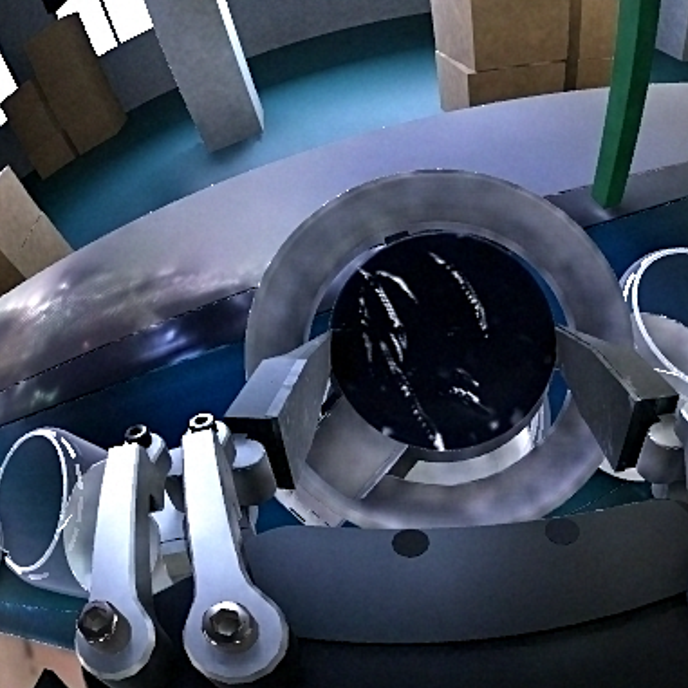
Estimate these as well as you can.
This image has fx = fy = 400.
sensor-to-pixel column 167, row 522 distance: 7 cm.
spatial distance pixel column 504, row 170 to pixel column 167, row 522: 71 cm.
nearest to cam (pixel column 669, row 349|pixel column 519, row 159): Pixel column 669, row 349.
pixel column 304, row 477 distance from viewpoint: 12 cm.
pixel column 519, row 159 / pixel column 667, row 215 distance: 29 cm.
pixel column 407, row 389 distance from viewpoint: 12 cm.
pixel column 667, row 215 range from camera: 48 cm.
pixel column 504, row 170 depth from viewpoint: 62 cm.
